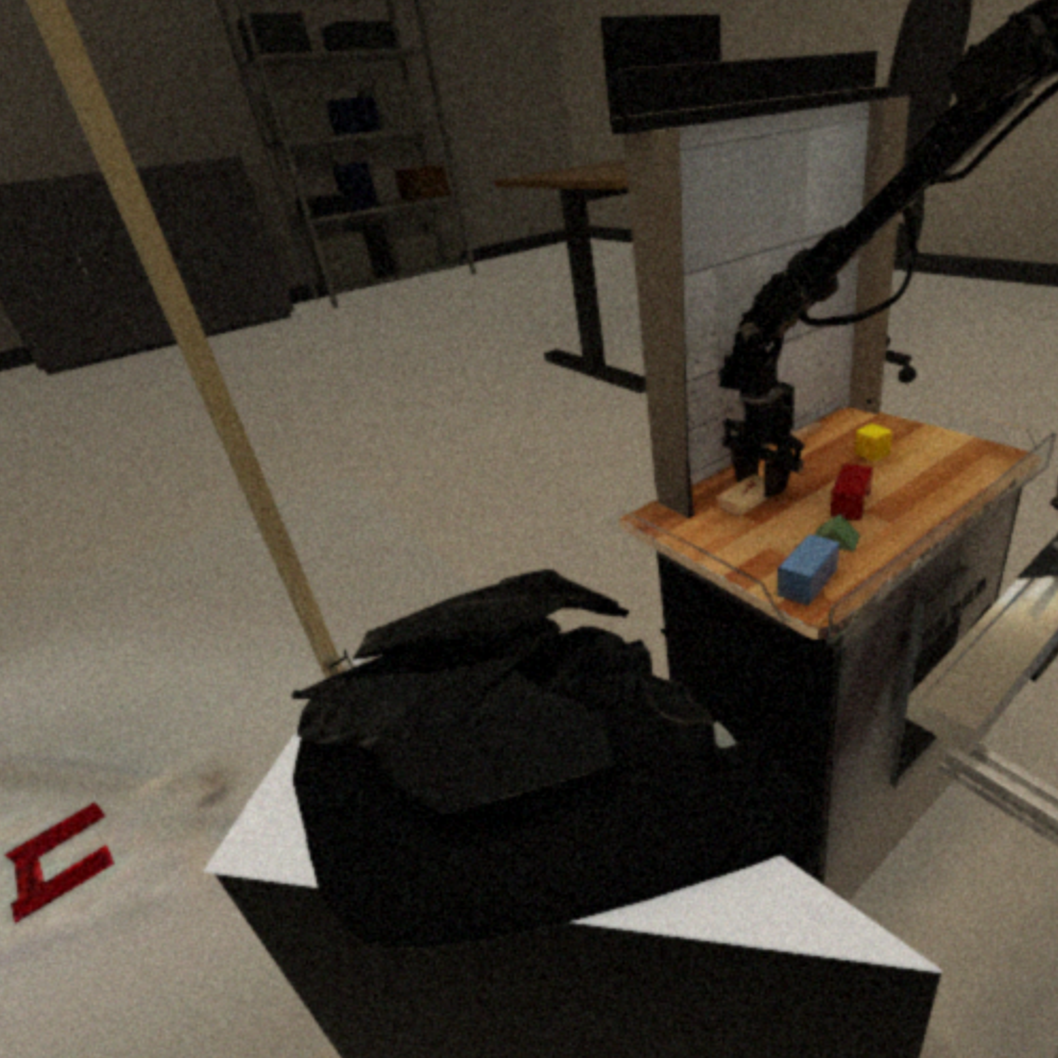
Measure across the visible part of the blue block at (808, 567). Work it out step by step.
Physical size ≈ 6.7 cm
Edges: (784, 599), (830, 539)
Size in the image = √((830 − 784)² + (599 − 539)²) = 76 px
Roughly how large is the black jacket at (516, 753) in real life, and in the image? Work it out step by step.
Physical size ≈ 29.7 cm
Edges: (297, 798), (709, 715)
Size in the image = √((709 − 297)² + (798 − 715)²) = 420 px
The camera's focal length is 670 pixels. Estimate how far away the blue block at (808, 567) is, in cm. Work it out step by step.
Distance from the camera = focal length × physical size / size in the image = 670 × 6.7 / 76 = 59.1 cm
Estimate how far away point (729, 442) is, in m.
0.720
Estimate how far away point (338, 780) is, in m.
0.475
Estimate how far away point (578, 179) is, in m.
2.190
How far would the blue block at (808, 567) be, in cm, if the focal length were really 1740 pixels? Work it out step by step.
Distance from the camera = focal length × physical size / size in the image = 1740 × 6.7 / 76 = 153.4 cm
